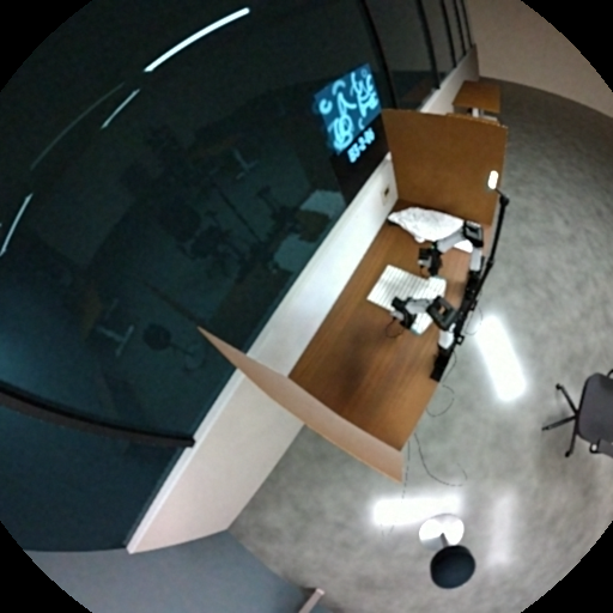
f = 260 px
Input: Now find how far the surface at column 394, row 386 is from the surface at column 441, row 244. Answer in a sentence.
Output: A straight line from the surface at column 441, row 244 to the surface at column 394, row 386 would be 0.78 meters long.
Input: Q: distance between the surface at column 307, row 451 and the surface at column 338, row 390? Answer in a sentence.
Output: A string stretched from the surface at column 307, row 451 to the surface at column 338, row 390 would measure 0.95 meters.
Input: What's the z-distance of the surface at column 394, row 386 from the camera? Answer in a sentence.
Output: The camera sees the surface at column 394, row 386 at a depth of 1.28 meters.
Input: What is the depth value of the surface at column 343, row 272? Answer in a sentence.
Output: The surface at column 343, row 272 sits 1.60 meters from the camera.
